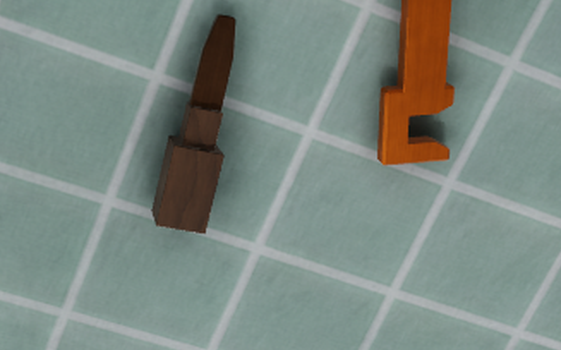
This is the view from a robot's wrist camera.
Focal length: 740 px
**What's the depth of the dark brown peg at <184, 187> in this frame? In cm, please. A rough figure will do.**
The distance between the lens and the dark brown peg at <184, 187> is 20 cm.

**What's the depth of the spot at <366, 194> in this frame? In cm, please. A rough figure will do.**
The distance between the lens and the spot at <366, 194> is 23 cm.

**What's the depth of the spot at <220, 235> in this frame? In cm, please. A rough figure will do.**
The distance between the lens and the spot at <220, 235> is 22 cm.

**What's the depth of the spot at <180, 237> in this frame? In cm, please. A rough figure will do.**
The distance between the lens and the spot at <180, 237> is 22 cm.

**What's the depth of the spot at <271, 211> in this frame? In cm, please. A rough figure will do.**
The distance between the lens and the spot at <271, 211> is 22 cm.

